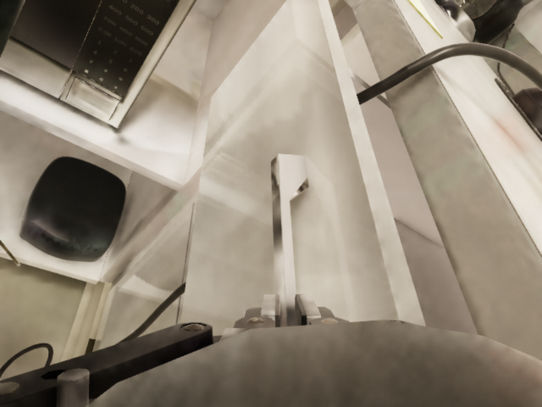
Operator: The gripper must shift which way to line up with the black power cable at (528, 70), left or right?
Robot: That's right.
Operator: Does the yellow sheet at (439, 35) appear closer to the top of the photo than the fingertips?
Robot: Yes.
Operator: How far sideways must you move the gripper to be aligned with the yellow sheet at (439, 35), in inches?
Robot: It comes to 8 in to the right.
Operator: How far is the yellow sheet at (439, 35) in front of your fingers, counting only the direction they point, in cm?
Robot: 28 cm or so.
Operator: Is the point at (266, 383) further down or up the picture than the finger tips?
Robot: The point at (266, 383) is further down in the picture.
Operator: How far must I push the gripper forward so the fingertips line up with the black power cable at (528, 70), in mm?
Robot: That'd be 123 mm.
